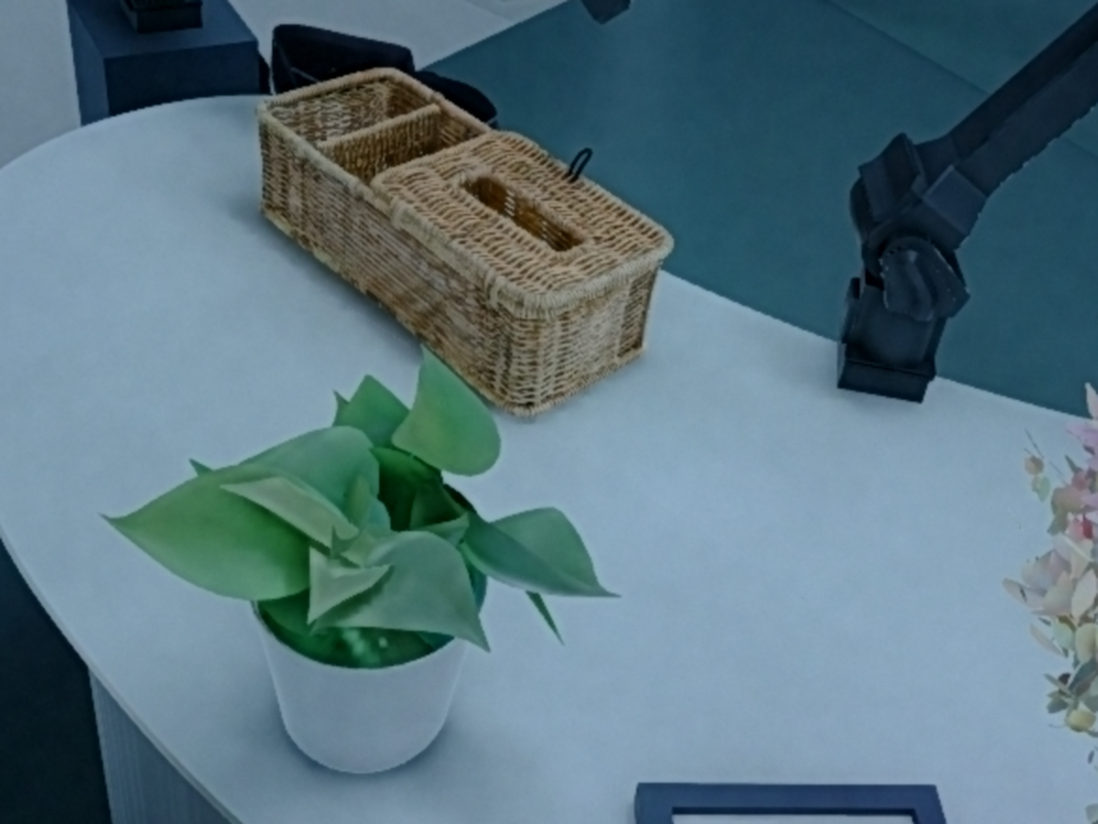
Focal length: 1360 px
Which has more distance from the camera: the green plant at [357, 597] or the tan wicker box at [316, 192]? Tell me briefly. The tan wicker box, I'd say.
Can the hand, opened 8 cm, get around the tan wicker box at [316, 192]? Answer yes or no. no
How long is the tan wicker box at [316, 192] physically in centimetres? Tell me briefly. About 33.0 cm, I think.
